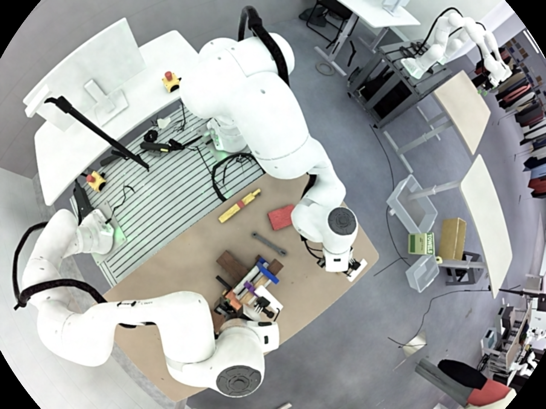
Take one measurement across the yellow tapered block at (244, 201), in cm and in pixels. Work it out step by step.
True size ≈ 19.0 cm
Edges: (219, 220), (260, 190)
Size in the image = √((260 − 219)² + (220 − 190)²) = 51 px
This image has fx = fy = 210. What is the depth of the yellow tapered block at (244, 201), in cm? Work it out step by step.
Distance = focal length × true size ÷ size in the image = 210 × 19.0 ÷ 51 = 78.2 cm
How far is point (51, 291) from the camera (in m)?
0.254
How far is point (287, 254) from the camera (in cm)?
80.7
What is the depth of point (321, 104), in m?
1.979
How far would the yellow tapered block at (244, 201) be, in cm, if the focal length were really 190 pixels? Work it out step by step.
Distance = focal length × true size ÷ size in the image = 190 × 19.0 ÷ 51 = 70.8 cm
